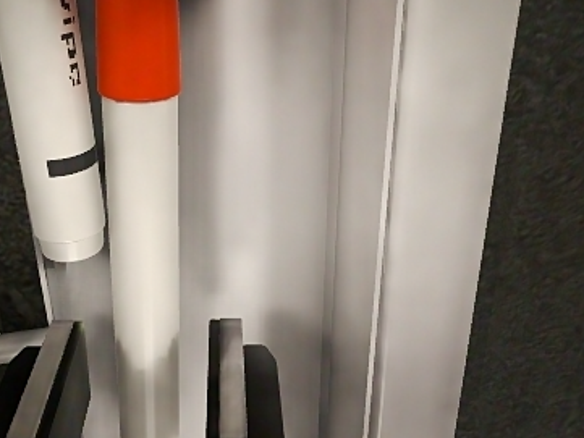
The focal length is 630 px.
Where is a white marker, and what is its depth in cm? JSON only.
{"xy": [148, 220], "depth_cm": 12.7}
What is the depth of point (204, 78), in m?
0.134
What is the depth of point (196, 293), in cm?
15.5
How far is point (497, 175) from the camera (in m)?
0.972
